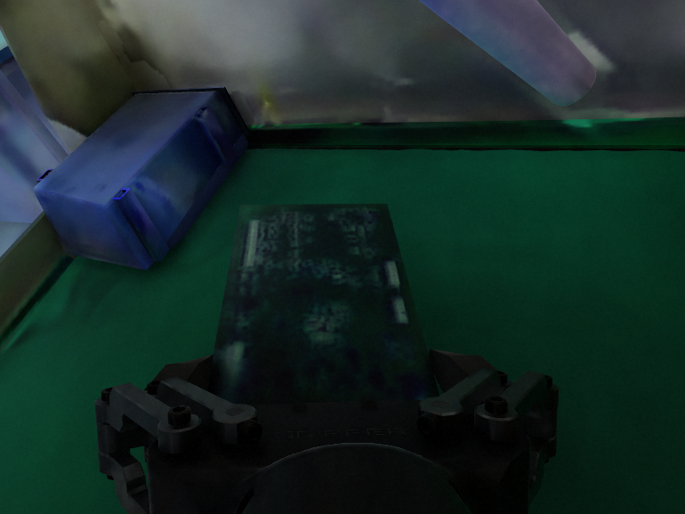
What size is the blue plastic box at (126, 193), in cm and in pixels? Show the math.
Physical size ≈ 23.2 cm
Endpoints: (65, 251), (230, 97)
Size in the image = sqrt((230 - 65)^2 + (251 - 97)^2) = 226 px
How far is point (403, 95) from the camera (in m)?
0.432
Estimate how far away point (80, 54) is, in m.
0.511
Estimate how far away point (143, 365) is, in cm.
38.6
